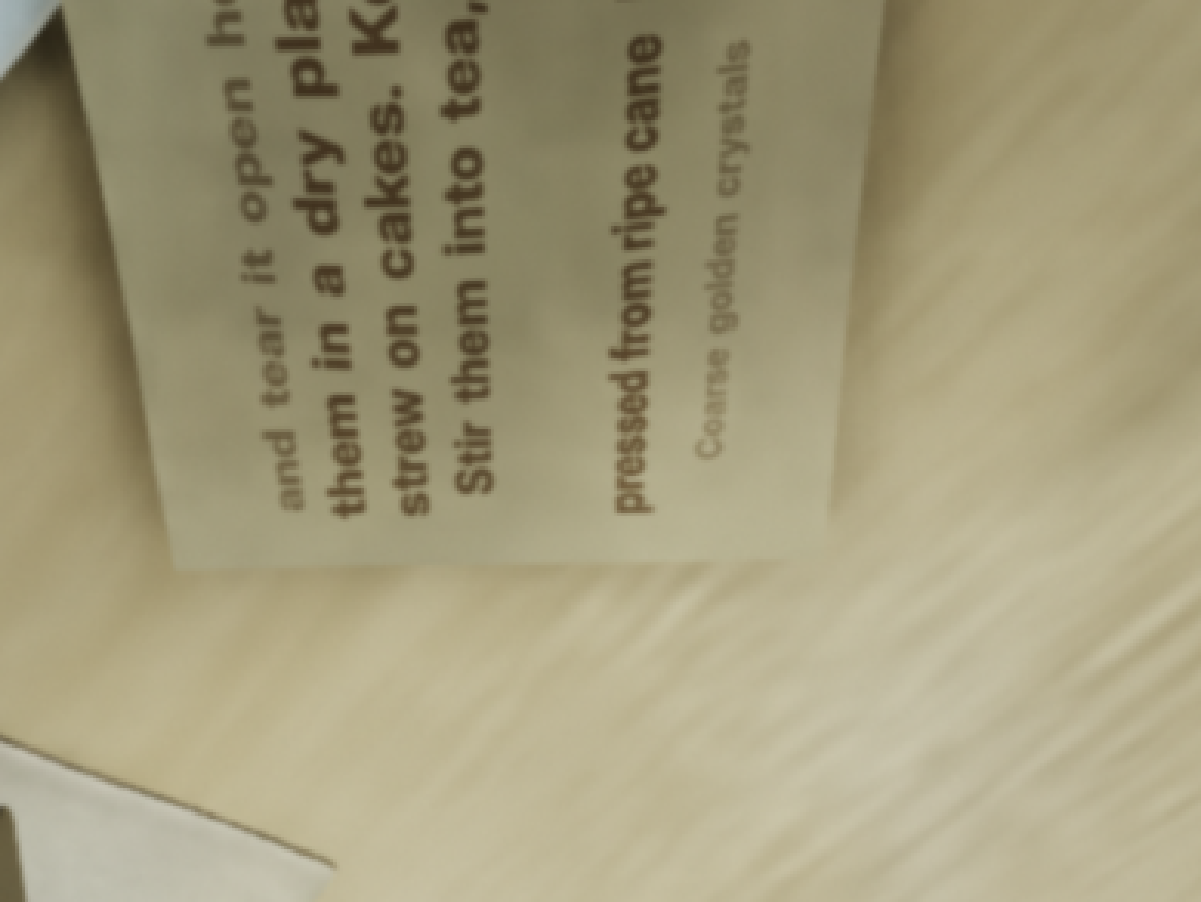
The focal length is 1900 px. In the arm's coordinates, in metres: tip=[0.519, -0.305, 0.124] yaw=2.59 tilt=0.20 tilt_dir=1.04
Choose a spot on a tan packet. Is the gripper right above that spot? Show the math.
Tan packet: at (622, 115)
Spot straight below the gripper: (599, 449)
Error right in the picture ≈ 0.000 m
Error up in the picture ≈ 0.027 m
Picture right, in the arm's axes = (cos(yaw), sin(yaw)) = (cos(2.59), sin(2.59)) = (-0.852, 0.524)
Picture up, in the arm's axes = (-sin(yaw), cos(yaw)) = (-0.524, -0.852)
Move = error right × picture right + error up × picture up = 0.000 × (-0.852, 0.524) + 0.027 × (-0.524, -0.852) = (-0.014, -0.023) m
New position = tip + move = (0.519, -0.305) + (-0.014, -0.023) = (0.505, -0.328) m
Length of the move = √((-0.014)² + (-0.023)²) = 0.027 m
Lined up (within 0.02 m)? 0.027 ≥ 0.02, so no
